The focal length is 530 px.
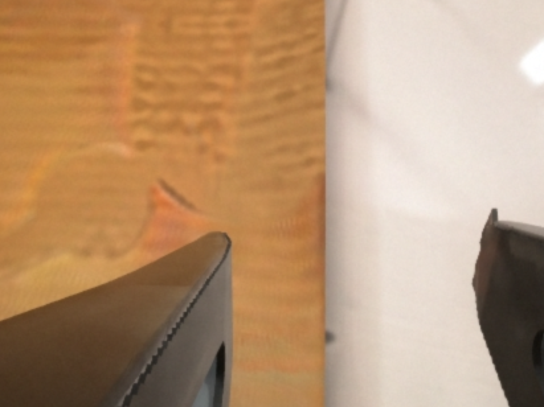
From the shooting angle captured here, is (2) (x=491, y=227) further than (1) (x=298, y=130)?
No

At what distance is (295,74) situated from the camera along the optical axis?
0.17 metres

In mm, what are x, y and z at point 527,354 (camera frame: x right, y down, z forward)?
(33, 19, 67)

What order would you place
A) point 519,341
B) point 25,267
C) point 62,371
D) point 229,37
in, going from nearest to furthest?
1. point 62,371
2. point 519,341
3. point 25,267
4. point 229,37

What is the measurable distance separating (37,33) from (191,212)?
3.32 inches

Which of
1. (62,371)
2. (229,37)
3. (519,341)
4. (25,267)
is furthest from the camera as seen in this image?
(229,37)

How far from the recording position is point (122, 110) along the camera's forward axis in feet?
0.57

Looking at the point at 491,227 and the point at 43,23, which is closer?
the point at 491,227

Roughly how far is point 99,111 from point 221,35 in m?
0.05

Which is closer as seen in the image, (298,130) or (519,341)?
(519,341)

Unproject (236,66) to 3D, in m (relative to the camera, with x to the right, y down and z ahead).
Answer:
(-0.012, -0.046, 0.178)

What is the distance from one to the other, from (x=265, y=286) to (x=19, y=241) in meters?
0.08

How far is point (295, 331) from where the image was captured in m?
0.14

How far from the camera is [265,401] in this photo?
141 mm

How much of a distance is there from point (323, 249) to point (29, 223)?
0.09 m

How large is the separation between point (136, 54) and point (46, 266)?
0.08m

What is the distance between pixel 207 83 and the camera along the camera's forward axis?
17.7cm

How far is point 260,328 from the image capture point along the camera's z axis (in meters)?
0.15

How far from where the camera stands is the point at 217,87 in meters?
0.18

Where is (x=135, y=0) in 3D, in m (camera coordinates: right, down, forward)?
(-0.048, -0.071, 0.188)

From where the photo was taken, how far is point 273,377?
0.14m

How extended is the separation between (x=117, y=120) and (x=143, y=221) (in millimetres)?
36

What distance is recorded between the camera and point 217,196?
0.16 meters
